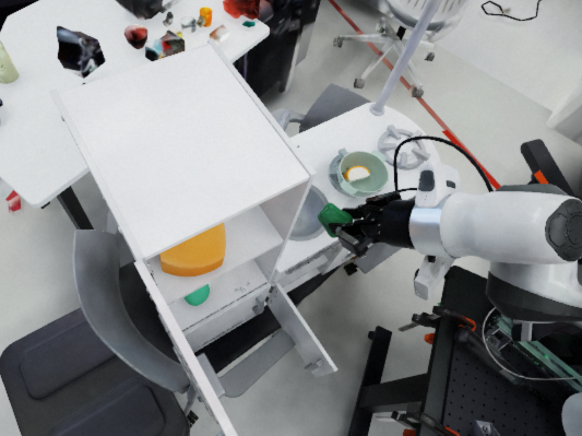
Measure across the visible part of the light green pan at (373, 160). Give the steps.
Actual size ≈ 12.6 cm
Edges: (337, 174), (388, 174)
Size in pixels = 388 - 337 = 51 px
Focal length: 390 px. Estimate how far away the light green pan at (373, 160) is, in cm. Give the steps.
Distance from the camera = focal length × actual size / size in pixels = 390 × 12.6 / 51 = 96.4 cm
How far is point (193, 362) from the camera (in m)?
0.355
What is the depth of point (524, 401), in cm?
90.2
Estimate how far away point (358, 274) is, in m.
1.830
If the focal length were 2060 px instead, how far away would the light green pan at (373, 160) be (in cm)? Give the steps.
Distance from the camera = focal length × actual size / size in pixels = 2060 × 12.6 / 51 = 508.9 cm
